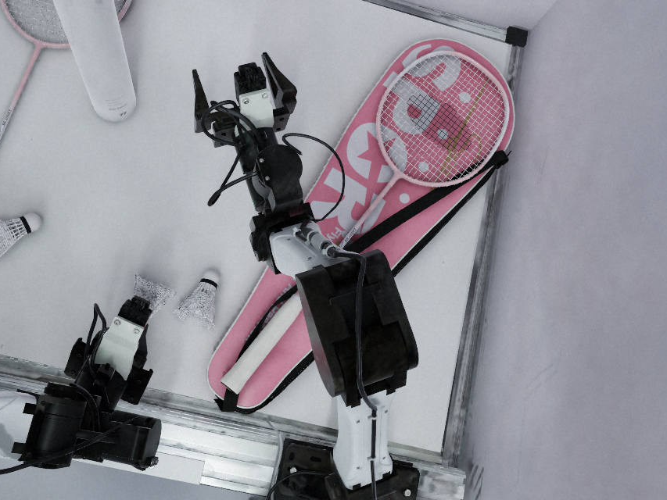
Okay, how far behind the surface at (x=531, y=374) does the surface at (x=309, y=14) sit (centimeters)? Answer in a sentence. Answer: The camera's distance to the surface at (x=309, y=14) is greater than its distance to the surface at (x=531, y=374) by 21.5 centimeters.
Okay, how far behind the surface at (x=136, y=430) does the white shuttlecock tube at (x=110, y=75) sit (centimeters)? Answer in a sentence. Answer: The camera's distance to the white shuttlecock tube at (x=110, y=75) is greater than its distance to the surface at (x=136, y=430) by 14.9 centimeters.
camera to the badminton racket at (x=396, y=176) distance pls
Answer in centimeters. Answer in a sentence. Answer: The camera sees the badminton racket at (x=396, y=176) at a depth of 105.4 centimeters.
In the actual world, the white shuttlecock tube at (x=110, y=75) is how far from the surface at (x=254, y=213) (centimeters)? Answer in a sentence. Answer: Between the white shuttlecock tube at (x=110, y=75) and the surface at (x=254, y=213), the distance is 29.0 centimeters.
What's the range from the camera to the surface at (x=28, y=36) (centimeters)? Answer in a sentence. Answer: The depth of the surface at (x=28, y=36) is 102.4 centimeters.
Tell me the distance from the viewpoint to the surface at (x=179, y=324). Answer in centimeters. Answer in a sentence. Answer: The camera's distance to the surface at (x=179, y=324) comes out to 99.2 centimeters.
I'm checking: the surface at (x=254, y=213) further than 55 centimeters from the camera? Answer: yes
